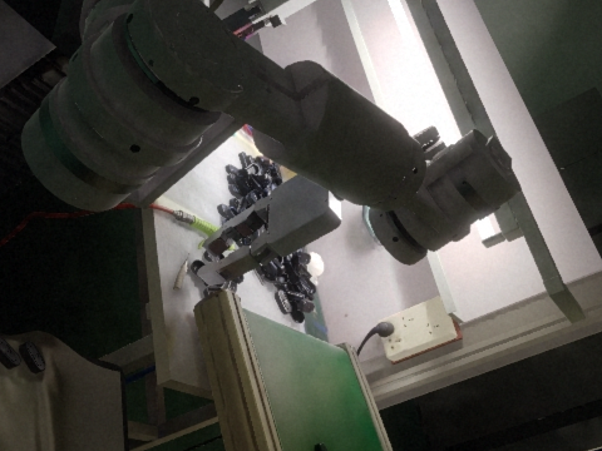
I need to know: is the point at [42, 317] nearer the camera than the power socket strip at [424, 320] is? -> Nope.
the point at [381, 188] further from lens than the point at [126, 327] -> Nope.
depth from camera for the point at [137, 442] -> 1.80 meters.
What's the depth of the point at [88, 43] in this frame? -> 0.50 meters.
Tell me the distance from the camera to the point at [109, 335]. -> 2.09 meters.
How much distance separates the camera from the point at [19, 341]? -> 1.09 meters.
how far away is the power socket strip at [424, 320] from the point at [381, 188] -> 0.91 meters.
